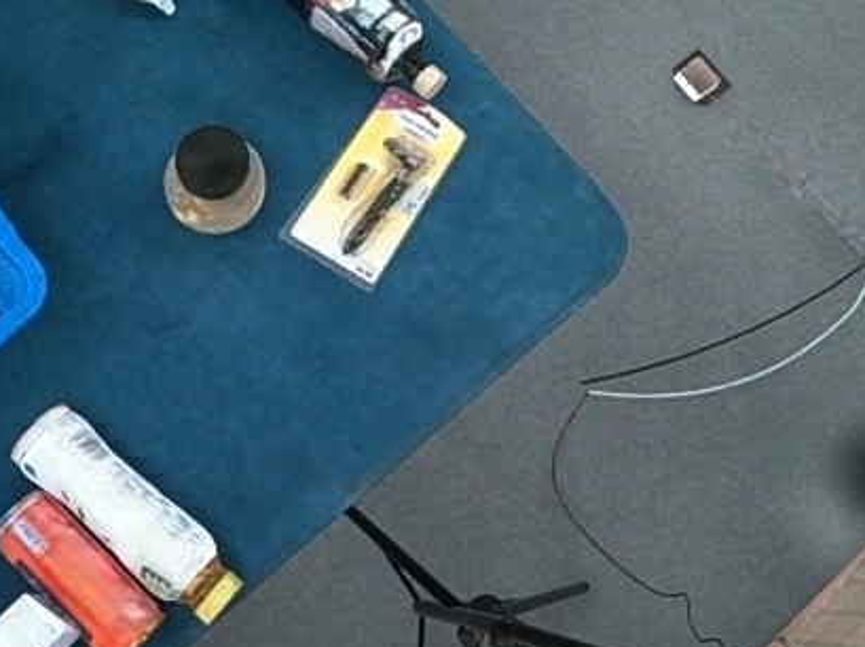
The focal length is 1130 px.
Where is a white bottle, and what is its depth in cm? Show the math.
Position in the image: (58, 434)
Opposite edges: (32, 425), (211, 591)
Size in pixels = √((211 − 32)² + (591 − 425)²) = 244 px
True size ≈ 20.0 cm
Distance from the camera = focal length × true size / size in pixels = 1130 × 20.0 / 244 = 92.6 cm
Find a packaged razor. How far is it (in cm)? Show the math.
Position in the image: (373, 180)
Opposite edges: (323, 265), (425, 101)
Size in pixels = √((425 − 323)² + (265 − 101)²) = 193 px
True size ≈ 19.9 cm
Distance from the camera = focal length × true size / size in pixels = 1130 × 19.9 / 193 = 116.5 cm
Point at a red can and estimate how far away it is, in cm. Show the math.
Position in the image: (94, 582)
Opposite edges: (12, 509), (141, 644)
Size in pixels = √((141 − 12)² + (644 − 509)²) = 187 px
True size ≈ 14.9 cm
Distance from the camera = focal length × true size / size in pixels = 1130 × 14.9 / 187 = 90.0 cm
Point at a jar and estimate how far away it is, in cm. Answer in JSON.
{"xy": [237, 216], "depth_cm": 102.4}
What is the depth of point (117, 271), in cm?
104.3
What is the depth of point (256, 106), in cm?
112.0
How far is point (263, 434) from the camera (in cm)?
101.0
